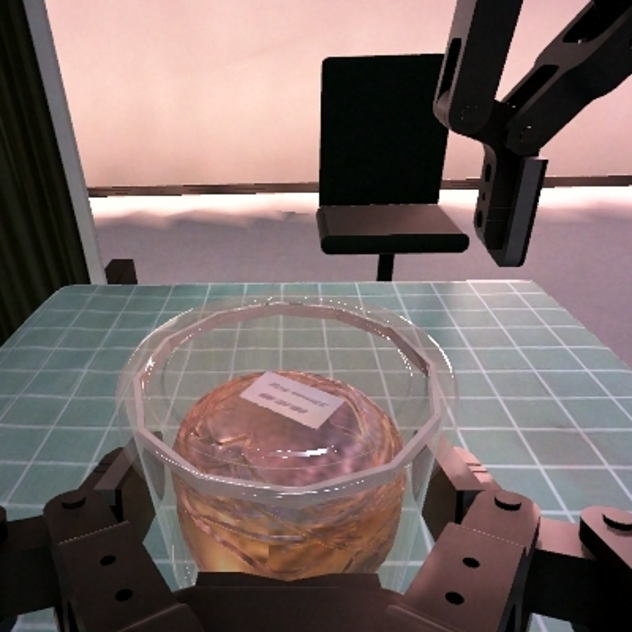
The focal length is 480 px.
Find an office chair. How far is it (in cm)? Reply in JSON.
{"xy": [373, 117], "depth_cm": 153.9}
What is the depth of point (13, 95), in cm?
90.2
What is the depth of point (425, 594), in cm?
6.8
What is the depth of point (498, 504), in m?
0.098
